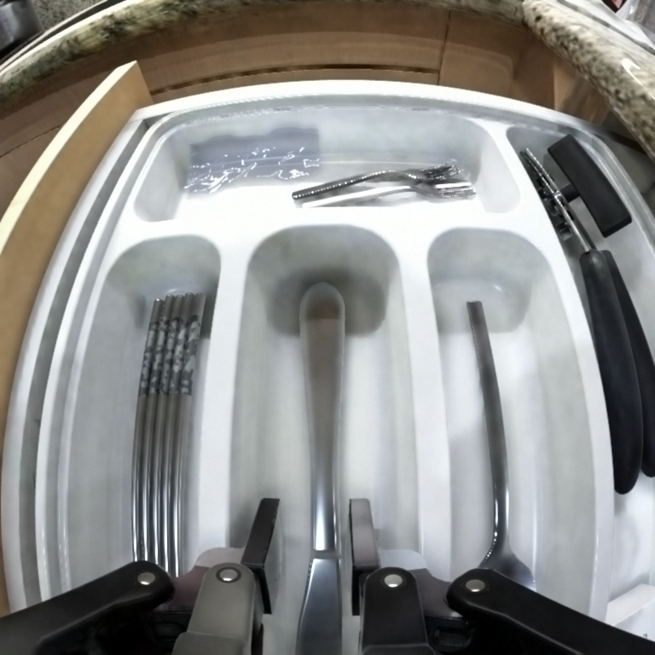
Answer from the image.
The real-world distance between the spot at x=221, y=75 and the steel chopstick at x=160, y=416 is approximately 0.332 m.
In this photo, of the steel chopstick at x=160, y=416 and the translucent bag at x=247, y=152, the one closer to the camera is the steel chopstick.
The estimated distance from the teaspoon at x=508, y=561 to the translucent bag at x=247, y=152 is 0.248 m.
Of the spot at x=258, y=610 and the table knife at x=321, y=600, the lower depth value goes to the spot at x=258, y=610.
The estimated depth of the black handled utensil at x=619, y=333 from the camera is 0.113 m.
